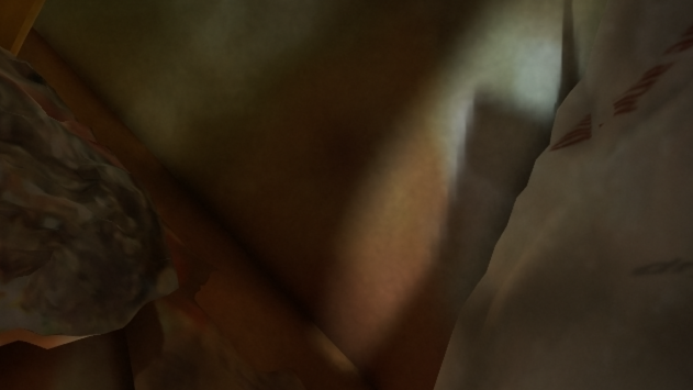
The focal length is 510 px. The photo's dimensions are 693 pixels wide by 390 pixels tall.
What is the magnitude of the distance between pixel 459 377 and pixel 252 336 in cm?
7.8

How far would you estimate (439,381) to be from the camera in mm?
165

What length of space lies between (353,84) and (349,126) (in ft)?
0.06

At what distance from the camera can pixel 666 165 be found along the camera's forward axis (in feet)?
0.40

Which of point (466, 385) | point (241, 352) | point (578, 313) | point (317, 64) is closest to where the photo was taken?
point (578, 313)

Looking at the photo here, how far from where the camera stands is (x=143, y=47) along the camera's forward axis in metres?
0.23

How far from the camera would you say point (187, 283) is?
0.18 m

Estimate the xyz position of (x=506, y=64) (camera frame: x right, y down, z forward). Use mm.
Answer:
(62, -51, 196)

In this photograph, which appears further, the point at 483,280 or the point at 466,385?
the point at 483,280

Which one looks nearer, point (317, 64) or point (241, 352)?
point (241, 352)

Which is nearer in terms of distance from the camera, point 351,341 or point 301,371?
point 301,371

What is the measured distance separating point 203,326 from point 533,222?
114 millimetres

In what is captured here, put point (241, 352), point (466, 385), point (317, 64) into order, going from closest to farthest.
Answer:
point (466, 385) → point (241, 352) → point (317, 64)

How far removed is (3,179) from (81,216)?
1.7 cm

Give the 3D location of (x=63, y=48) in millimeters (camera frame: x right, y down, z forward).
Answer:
(-131, -68, 235)

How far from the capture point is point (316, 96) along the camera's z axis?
21.3cm

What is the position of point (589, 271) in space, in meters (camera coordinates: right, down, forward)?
(0.062, 0.020, 0.129)

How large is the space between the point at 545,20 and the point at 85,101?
0.637 ft

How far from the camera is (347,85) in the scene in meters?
0.21

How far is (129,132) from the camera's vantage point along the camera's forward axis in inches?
9.13

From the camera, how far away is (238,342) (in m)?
0.18

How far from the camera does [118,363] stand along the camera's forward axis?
0.14m
